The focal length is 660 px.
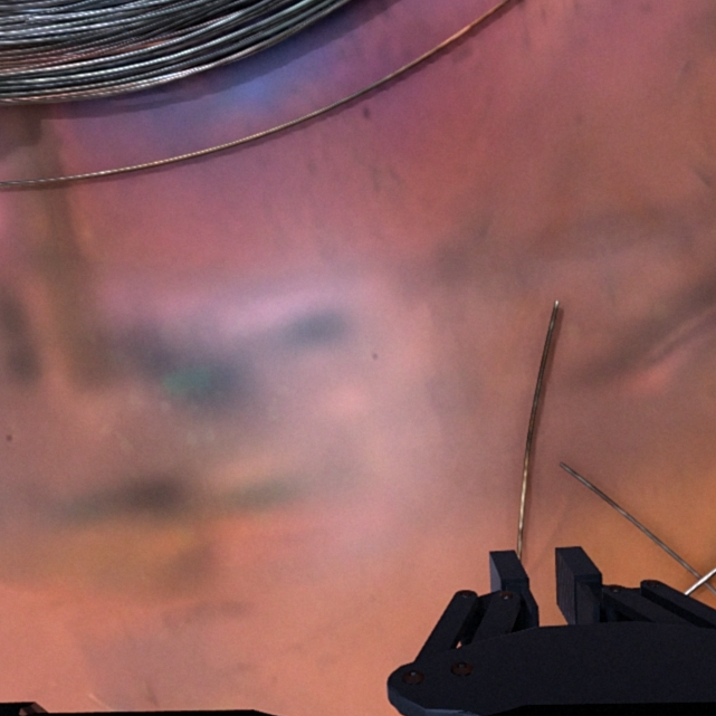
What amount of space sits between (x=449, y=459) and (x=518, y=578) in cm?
8.3

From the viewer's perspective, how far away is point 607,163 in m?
0.24

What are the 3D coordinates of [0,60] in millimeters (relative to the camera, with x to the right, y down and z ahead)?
(-130, -108, 244)

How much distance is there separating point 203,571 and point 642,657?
0.18 meters

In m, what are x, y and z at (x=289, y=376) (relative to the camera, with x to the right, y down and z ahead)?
(-0.026, 0.007, 0.258)

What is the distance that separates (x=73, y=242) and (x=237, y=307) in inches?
2.63

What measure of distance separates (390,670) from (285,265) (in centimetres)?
16.8

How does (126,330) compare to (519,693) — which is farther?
(126,330)

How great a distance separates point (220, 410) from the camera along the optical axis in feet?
0.85

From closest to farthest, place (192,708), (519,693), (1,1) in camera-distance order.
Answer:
(519,693) → (1,1) → (192,708)

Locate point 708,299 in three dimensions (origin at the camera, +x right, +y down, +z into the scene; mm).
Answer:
(135, -22, 249)

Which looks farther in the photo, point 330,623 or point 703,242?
point 330,623

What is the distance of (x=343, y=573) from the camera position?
0.27m

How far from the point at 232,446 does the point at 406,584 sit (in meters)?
0.09

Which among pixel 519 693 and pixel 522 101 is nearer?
pixel 519 693

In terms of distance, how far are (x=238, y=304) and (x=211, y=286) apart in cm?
1.2

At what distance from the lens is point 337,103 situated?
0.24m

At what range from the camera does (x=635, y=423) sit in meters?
0.26

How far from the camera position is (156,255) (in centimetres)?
25.5

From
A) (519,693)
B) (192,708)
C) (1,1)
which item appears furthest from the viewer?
(192,708)

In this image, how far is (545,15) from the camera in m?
0.24

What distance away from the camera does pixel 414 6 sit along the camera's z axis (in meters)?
0.24

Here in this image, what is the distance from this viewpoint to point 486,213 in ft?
0.82
